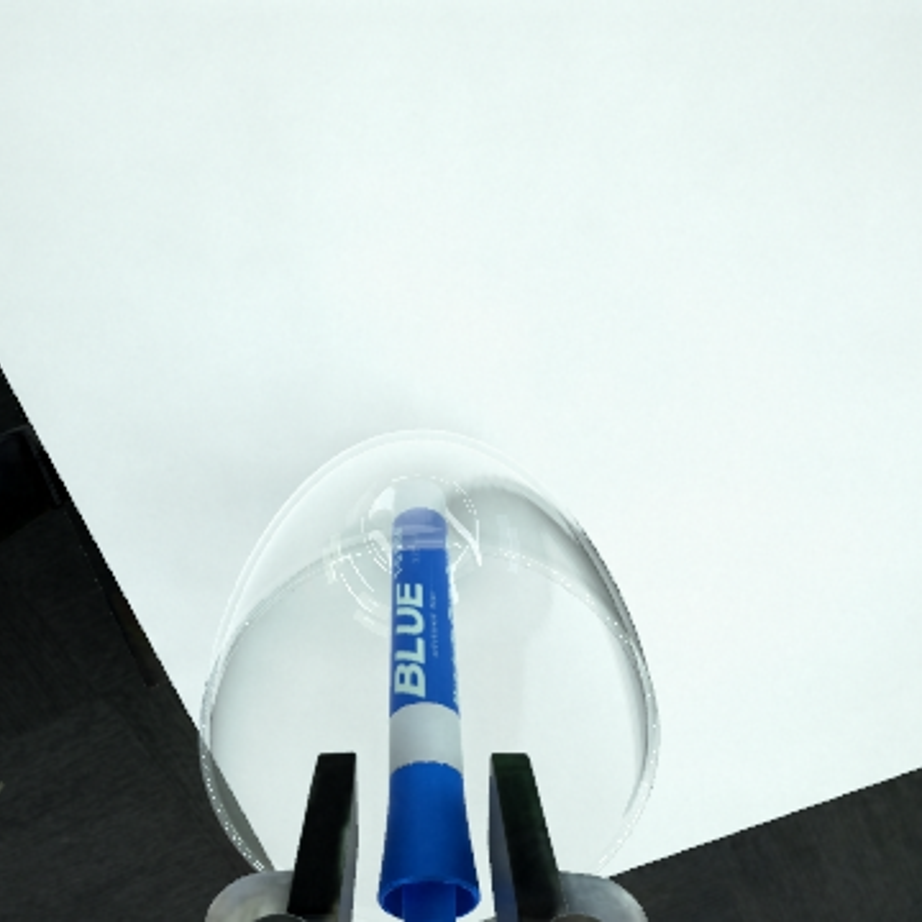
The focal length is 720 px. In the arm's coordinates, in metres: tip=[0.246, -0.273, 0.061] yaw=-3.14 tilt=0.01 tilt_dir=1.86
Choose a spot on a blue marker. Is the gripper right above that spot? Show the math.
Blue marker: pixel (428, 720)
Going straight down, the gripper lands at: (421, 769)
Offset right in the image ≈ 0.002 m
Offset up in the image ≈ 0.004 m
Image right, in the arm's axes = (cos(yaw), sin(yaw)) = (cos(-3.14), sin(-3.14)) = (-1.000, -0.002)
Image up, in the arm's axes = (-sin(yaw), cos(yaw)) = (0.002, -1.000)
Move = offset right × image right + offset up × image up = 0.002 × (-1.000, -0.002) + 0.004 × (0.002, -1.000) = (-0.002, -0.004) m
New position = tip + move = (0.246, -0.273) + (-0.002, -0.004) = (0.244, -0.277) m
Distance to move = √((-0.002)² + (-0.004)²) = 0.004 m
Lined up (within 0.02 m)? 0.004 < 0.02, so yes
